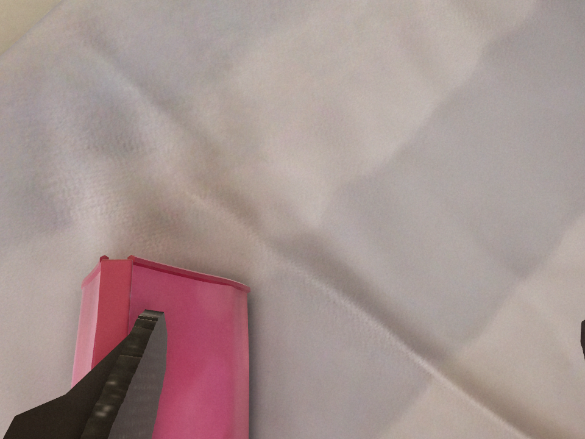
The spot at (241, 311) lies at roughly 0.216 m from the camera.
From where the picture was taken, the spot at (111, 397) is about 0.101 m away.
Measured from the camera, the spot at (189, 288) is 0.189 m away.
Measured from the camera, the closer of the spot at (207, 376) and the spot at (133, 353) is the spot at (133, 353).
Ranking the spot at (234, 291) and the spot at (52, 417) by depth, the farther comes out as the spot at (234, 291).
distance from the spot at (189, 288) to the spot at (111, 397) is roughly 0.088 m
The direct distance between the spot at (207, 376) and the spot at (234, 291) works out to 0.028 m.
